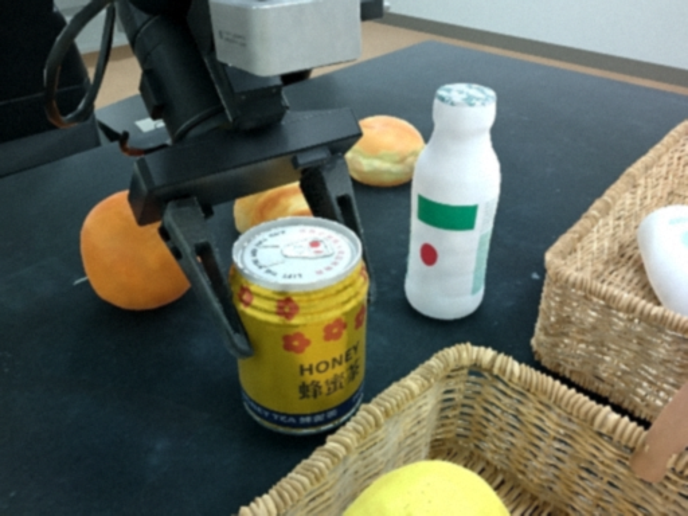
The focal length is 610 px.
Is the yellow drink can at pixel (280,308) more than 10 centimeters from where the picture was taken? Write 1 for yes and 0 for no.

1

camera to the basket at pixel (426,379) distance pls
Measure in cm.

24.9

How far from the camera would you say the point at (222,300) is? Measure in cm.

27.5

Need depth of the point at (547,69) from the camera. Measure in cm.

81.8

